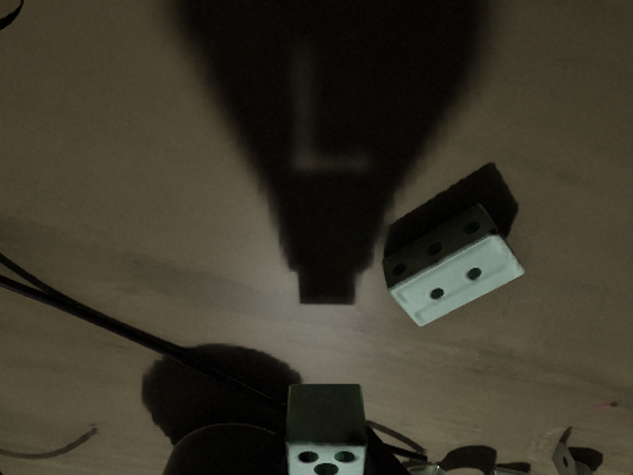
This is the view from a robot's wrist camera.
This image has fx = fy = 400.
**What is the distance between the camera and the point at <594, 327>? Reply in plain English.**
In this image, the depth of the point at <594, 327> is roughly 15.5 cm.

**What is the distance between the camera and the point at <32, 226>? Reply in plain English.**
In this image, the depth of the point at <32, 226> is roughly 13.3 cm.

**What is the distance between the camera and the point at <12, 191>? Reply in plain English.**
In this image, the depth of the point at <12, 191> is roughly 12.6 cm.

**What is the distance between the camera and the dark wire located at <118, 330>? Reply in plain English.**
In this image, the depth of the dark wire located at <118, 330> is roughly 15.4 cm.

